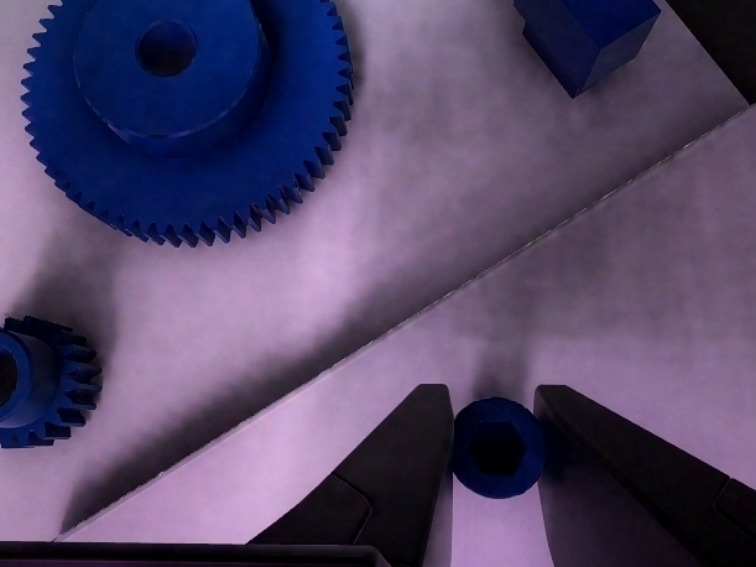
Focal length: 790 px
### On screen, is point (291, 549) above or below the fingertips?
below

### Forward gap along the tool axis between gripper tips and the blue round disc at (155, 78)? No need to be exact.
0.04 m

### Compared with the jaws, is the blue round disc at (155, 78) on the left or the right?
left

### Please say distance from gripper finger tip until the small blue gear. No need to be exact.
0.07 m

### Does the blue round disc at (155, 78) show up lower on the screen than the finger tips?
no

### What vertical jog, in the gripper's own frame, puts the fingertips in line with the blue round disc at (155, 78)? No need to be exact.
up 0.04 m

